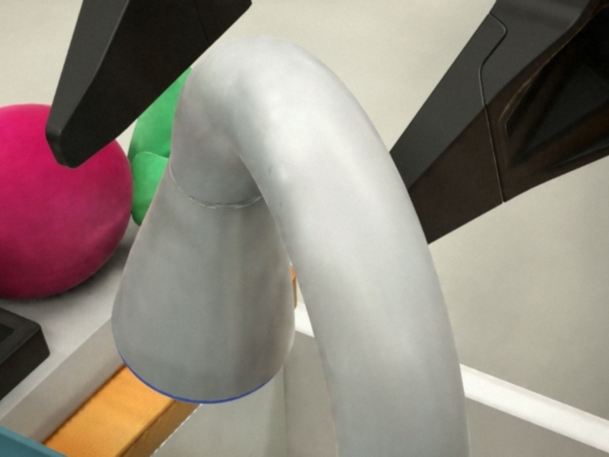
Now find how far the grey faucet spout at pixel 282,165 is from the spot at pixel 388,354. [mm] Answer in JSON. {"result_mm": 33}
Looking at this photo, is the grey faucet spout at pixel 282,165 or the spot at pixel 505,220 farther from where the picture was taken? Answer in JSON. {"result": "spot at pixel 505,220"}
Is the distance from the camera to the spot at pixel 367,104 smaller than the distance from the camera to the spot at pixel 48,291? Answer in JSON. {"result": false}
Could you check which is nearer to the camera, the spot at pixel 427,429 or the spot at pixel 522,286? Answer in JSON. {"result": "spot at pixel 427,429"}
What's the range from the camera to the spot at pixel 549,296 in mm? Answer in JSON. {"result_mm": 1489}
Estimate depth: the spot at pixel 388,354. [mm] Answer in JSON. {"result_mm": 282}
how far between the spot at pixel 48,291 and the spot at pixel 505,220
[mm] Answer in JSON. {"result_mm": 1019}
